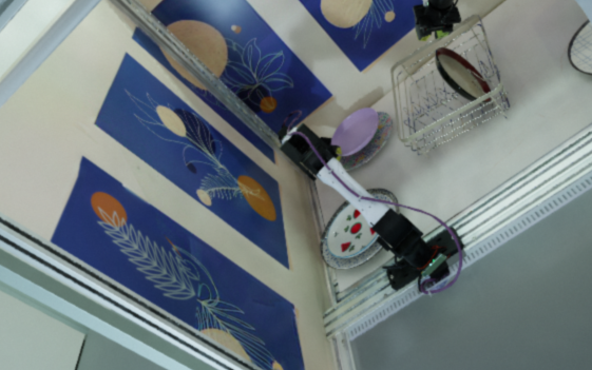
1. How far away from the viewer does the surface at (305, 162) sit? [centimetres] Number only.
133
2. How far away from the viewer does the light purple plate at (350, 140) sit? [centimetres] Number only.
181
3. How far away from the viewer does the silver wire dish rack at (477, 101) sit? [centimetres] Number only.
135
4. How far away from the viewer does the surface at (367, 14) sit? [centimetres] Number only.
174
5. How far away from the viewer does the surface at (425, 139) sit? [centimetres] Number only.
158
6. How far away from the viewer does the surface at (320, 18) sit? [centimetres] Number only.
173
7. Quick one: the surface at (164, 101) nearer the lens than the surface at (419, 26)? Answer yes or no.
no
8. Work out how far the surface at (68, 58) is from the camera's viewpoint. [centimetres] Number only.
121
